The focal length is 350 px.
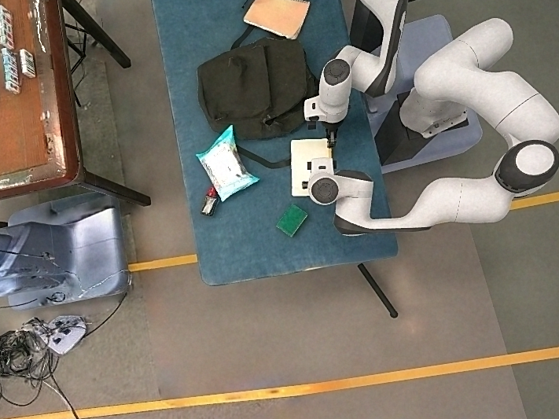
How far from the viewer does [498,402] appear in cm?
186.4

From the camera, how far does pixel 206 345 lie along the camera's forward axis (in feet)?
6.608

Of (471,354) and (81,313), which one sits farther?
(81,313)

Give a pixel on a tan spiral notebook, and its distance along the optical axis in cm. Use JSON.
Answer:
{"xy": [273, 13], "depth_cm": 139.0}

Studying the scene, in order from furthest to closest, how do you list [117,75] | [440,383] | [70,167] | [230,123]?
[117,75]
[440,383]
[70,167]
[230,123]

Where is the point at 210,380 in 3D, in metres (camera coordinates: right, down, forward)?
(-0.409, 1.003, 1.984)

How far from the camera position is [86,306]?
2100 mm

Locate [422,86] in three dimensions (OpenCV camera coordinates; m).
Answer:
(0.365, -0.314, 0.955)

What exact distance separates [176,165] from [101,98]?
68.4 centimetres

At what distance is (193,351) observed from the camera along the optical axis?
201.4 cm

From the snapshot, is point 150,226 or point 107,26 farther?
point 107,26

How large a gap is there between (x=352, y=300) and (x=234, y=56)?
4.548ft

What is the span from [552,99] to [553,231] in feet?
2.400

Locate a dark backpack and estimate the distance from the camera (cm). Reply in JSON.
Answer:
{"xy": [251, 103], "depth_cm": 133.5}

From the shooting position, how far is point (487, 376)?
6.190 ft

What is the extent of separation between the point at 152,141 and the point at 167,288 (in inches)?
36.11

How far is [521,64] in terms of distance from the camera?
2.113m

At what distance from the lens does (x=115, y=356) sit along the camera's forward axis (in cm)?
204.3

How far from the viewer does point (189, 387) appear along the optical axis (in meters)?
1.986
